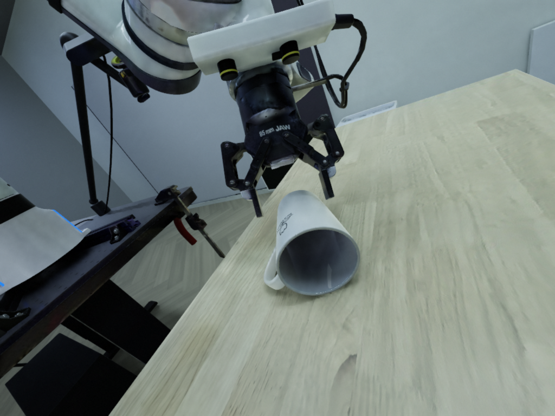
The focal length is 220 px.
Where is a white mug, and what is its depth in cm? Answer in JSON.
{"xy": [302, 235], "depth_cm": 32.5}
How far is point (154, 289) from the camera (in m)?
1.750
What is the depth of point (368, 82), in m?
1.438
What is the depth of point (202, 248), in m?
1.960
